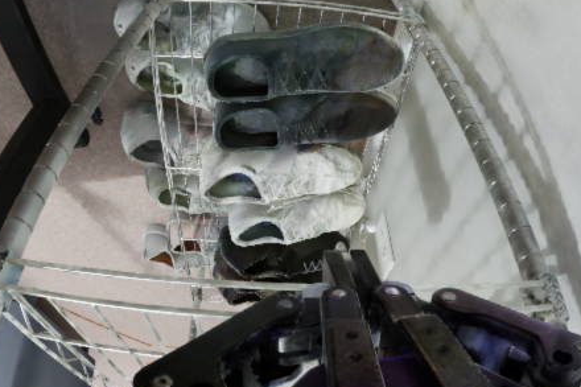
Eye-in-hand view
Operator: Tool tip moves 9 inches along its heading. Still short of the black shoe at (254, 77) afterwards?
Robot: yep
Operator: Quick one: lateral offset from the jaws to the black shoe at (254, 77), in inches? Number only. Use signs: + is right.
Robot: -2.4
Operator: The black shoe at (254, 77) relative to the end effector axis, up/down, as seen from the wrist camera, in inches? Number only. Use signs: + is down.
Robot: -4.3
